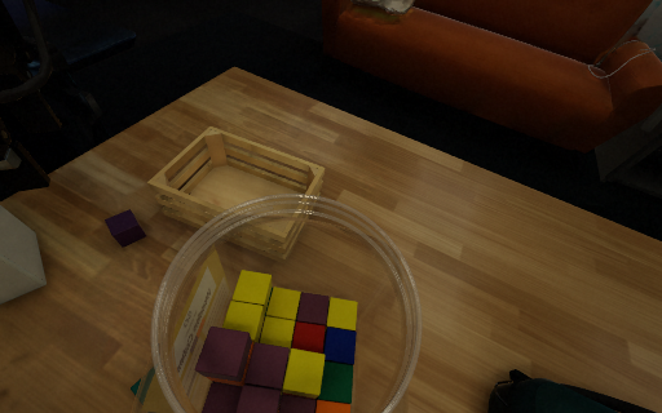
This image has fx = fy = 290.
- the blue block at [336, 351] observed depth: 23 cm
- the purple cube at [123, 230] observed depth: 30 cm
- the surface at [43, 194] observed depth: 34 cm
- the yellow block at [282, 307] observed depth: 24 cm
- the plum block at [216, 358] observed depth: 17 cm
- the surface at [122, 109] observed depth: 152 cm
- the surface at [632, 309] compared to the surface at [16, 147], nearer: The surface at [16, 147]
